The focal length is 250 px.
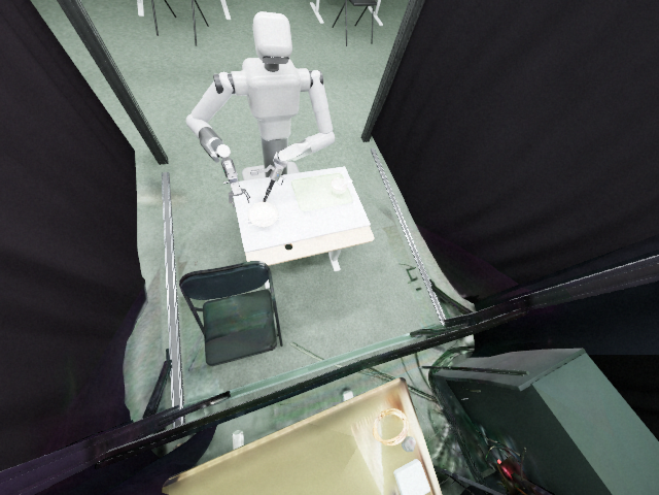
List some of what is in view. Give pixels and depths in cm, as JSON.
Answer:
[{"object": "light green tray", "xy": [318, 189], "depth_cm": 165.9}, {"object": "cream plate", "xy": [267, 207], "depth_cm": 152.7}, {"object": "folding chair", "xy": [238, 334], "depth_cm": 138.3}]

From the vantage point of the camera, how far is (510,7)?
4.289 feet

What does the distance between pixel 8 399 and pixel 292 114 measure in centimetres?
164.3

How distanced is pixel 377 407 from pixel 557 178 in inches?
58.29

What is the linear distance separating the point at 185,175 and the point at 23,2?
118.9 cm

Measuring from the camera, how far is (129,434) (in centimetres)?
103.1

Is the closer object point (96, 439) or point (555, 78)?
point (96, 439)

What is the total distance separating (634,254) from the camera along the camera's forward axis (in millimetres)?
1116

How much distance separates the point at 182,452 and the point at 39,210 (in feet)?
4.15

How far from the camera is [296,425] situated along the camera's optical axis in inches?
40.16

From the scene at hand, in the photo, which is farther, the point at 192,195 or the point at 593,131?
the point at 192,195

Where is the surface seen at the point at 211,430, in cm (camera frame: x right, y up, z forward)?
(-67.1, -104.0, 139.7)

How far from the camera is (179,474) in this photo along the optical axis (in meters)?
0.91

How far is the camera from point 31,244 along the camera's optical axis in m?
0.98

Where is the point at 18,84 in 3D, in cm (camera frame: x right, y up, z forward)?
(-140.6, 73.7, 110.8)

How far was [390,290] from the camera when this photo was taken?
2.13 meters

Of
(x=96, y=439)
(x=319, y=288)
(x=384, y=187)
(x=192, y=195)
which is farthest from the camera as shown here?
(x=384, y=187)

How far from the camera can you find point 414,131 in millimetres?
2106
